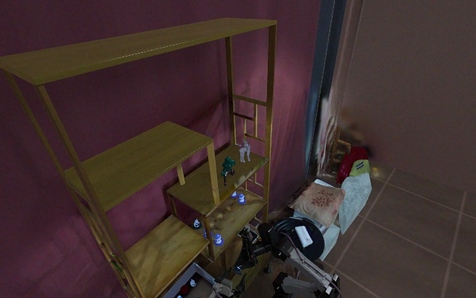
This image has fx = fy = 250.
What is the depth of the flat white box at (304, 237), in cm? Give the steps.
Physical size ~ 13.8 cm
Edges: (299, 226), (308, 245)
Apparent size = sqrt((308 - 299)**2 + (245 - 226)**2) = 21 px
Distance = focal length * physical size / apparent size = 250 * 13.8 / 21 = 164.3 cm
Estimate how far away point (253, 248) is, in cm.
110.4
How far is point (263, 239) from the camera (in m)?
1.092
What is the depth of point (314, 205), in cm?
192.5
